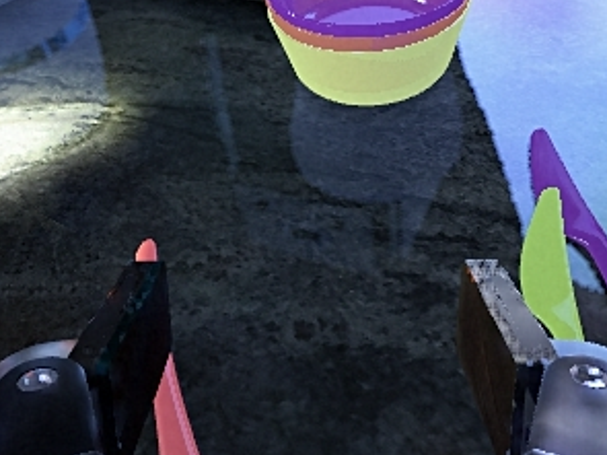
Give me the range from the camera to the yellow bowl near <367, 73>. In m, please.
0.339 m.
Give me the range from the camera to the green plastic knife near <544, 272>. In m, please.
0.276 m.
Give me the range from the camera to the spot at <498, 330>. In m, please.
0.103 m.
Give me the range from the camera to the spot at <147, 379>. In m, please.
0.116 m.
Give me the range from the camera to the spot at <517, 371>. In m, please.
0.094 m.
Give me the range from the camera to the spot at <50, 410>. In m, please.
0.081 m.
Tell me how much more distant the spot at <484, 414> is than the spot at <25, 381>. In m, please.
0.026 m.
